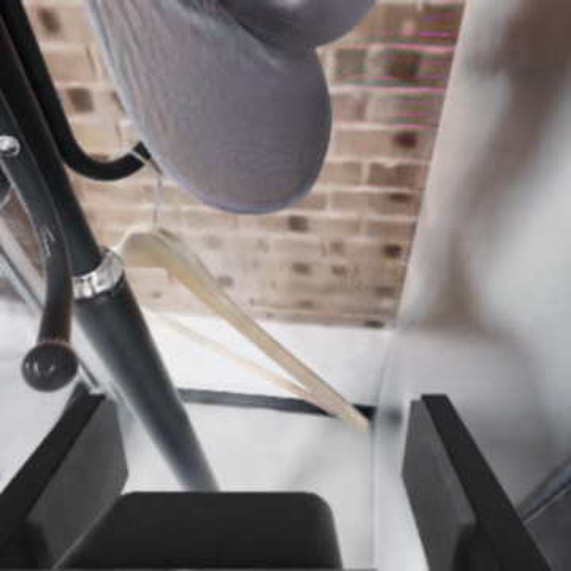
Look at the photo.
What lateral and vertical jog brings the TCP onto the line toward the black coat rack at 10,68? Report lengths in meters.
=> left 0.130 m, up 0.101 m
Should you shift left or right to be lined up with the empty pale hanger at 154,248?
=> left
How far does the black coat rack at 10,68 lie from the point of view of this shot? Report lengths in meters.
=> about 0.210 m
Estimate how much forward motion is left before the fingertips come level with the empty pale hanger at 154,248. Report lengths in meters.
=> about 0.271 m
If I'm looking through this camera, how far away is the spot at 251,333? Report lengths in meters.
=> about 0.395 m
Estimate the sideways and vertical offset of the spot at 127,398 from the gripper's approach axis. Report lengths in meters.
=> left 0.156 m, down 0.184 m
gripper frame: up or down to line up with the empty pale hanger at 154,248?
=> down
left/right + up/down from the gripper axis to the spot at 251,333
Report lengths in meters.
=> left 0.030 m, down 0.109 m
